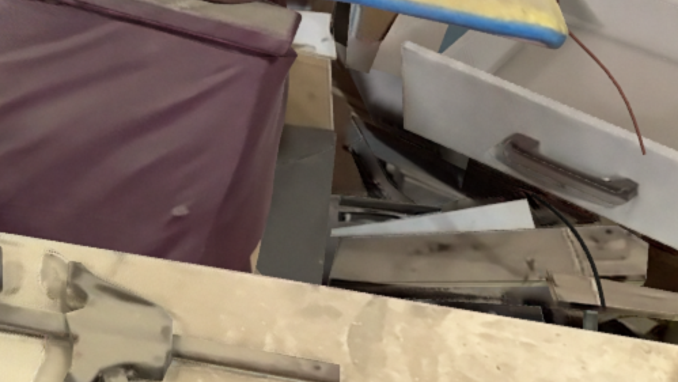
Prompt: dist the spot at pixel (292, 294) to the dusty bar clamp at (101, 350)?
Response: About 0.18 m

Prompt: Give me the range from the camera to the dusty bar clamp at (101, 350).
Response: About 1.28 m

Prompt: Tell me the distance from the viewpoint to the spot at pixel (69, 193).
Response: About 1.73 m

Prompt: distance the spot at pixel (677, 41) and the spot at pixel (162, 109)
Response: About 1.08 m

